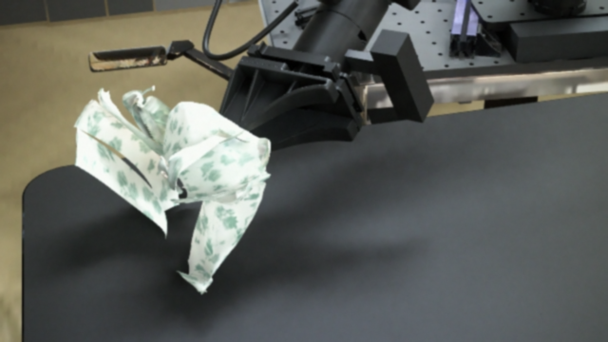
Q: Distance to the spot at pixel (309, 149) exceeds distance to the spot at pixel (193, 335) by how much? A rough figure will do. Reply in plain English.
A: The spot at pixel (309, 149) is farther from the camera than the spot at pixel (193, 335) by 23 cm.
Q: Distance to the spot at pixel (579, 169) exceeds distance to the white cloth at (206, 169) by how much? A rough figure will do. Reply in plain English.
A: The spot at pixel (579, 169) is farther from the camera than the white cloth at (206, 169) by 18 cm.
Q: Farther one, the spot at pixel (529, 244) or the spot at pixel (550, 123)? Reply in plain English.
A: Between the spot at pixel (529, 244) and the spot at pixel (550, 123), the object deeper in the scene is the spot at pixel (550, 123).
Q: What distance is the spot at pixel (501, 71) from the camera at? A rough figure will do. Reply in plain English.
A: The depth of the spot at pixel (501, 71) is 118 cm.
